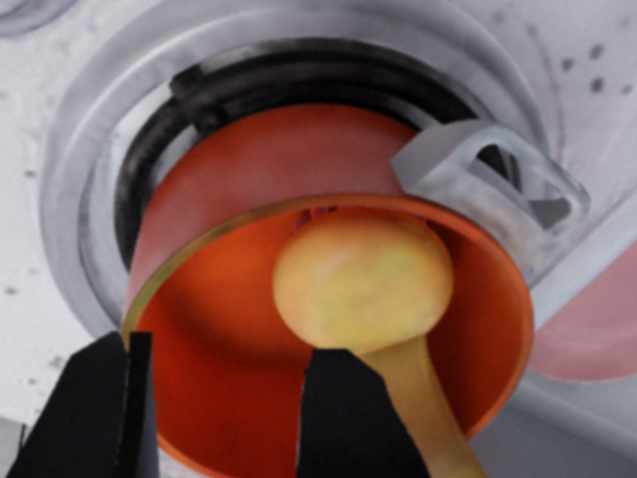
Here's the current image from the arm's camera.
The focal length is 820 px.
**Question:** Is the distance from the camera to the spot at pixel (0, 364) smaller than the distance from the camera to the spot at pixel (592, 366)?
A: Yes B: No
**Answer:** A

**Question:** The spot at pixel (485, 7) or the spot at pixel (92, 397), which one's closer?
A: the spot at pixel (485, 7) B: the spot at pixel (92, 397)
**Answer:** B

**Question:** How far is the spot at pixel (190, 304) from the spot at pixel (592, 366)?
A: 14 inches B: 9 inches
**Answer:** B

**Question:** Please report the distance between the lens and the spot at pixel (190, 304).
A: 8 inches B: 5 inches
**Answer:** A

**Question:** how far between the spot at pixel (92, 397) and the spot at pixel (0, 364)
A: 6 inches B: 3 inches C: 2 inches
**Answer:** A

